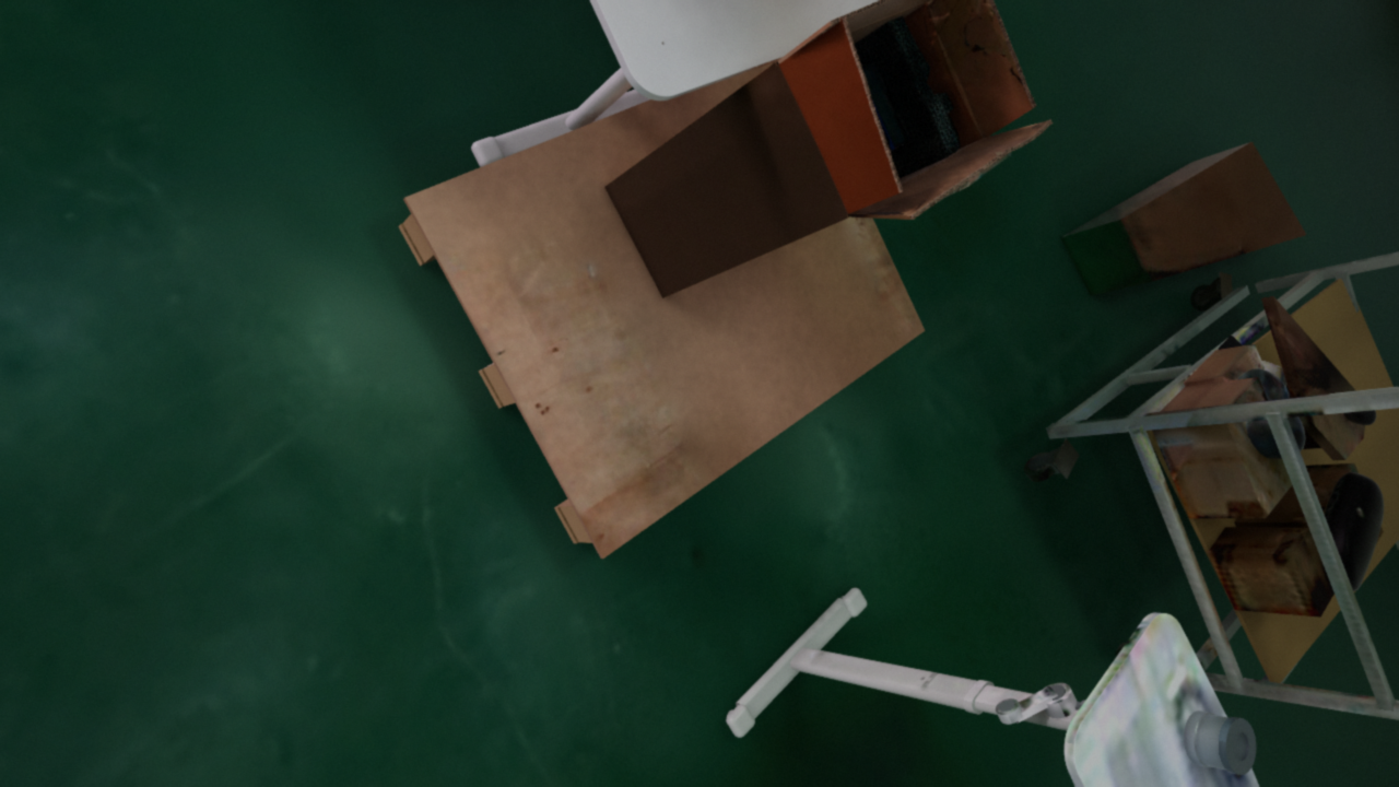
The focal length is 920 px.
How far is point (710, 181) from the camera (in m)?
1.681
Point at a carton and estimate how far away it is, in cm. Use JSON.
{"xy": [1115, 234], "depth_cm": 285.3}
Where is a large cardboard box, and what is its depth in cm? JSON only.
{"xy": [790, 140], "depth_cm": 148.2}
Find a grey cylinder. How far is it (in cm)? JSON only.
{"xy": [1207, 731], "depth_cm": 146.4}
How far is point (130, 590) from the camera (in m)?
1.575
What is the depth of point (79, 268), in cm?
159.1
